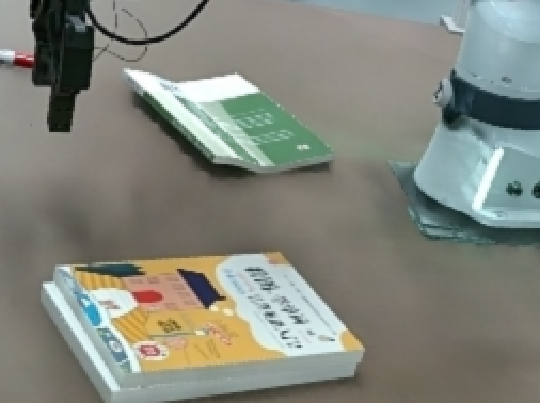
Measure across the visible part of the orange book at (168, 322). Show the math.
Real span ≈ 23.5 cm
Endpoints: (81, 328), (332, 311)
Span in the image = √((332 − 81)² + (328 − 311)²) = 252 px
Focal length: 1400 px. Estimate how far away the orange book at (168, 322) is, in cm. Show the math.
Distance from the camera = focal length × real span / span in the image = 1400 × 23.5 / 252 = 130.6 cm
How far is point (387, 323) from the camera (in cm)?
136.1
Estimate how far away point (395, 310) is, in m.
1.39
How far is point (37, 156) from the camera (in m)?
1.52
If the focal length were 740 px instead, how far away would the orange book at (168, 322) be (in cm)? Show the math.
Distance from the camera = focal length × real span / span in the image = 740 × 23.5 / 252 = 69.0 cm
